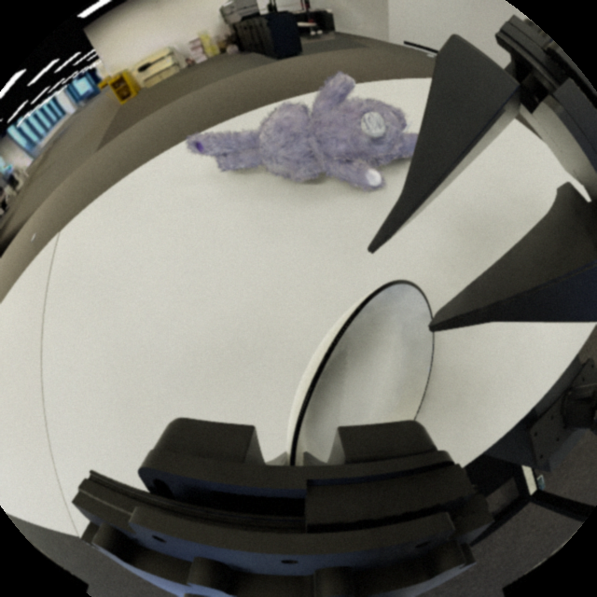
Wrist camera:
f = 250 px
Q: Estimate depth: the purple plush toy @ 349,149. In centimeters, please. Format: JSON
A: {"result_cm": 27.3}
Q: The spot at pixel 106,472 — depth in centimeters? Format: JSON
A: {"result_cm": 23.2}
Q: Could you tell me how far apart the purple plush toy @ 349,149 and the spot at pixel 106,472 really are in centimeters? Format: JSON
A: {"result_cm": 57.3}
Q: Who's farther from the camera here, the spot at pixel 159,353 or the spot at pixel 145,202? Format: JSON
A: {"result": "spot at pixel 145,202"}
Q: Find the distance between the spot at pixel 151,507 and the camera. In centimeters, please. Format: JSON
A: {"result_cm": 2.8}
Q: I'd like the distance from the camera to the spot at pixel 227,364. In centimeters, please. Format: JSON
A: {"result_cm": 27.5}
